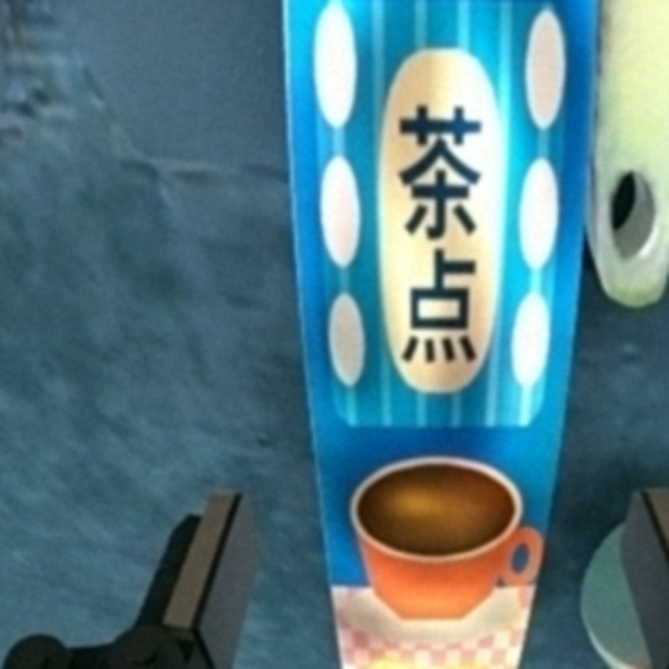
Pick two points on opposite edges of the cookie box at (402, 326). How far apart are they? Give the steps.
True size ≈ 5.1 cm
Edge pixels: (302, 326), (574, 326)
Size in pixels = 574 - 302 = 272 px
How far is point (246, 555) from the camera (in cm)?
11.9
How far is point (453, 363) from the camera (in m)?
0.121
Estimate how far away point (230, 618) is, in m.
0.104
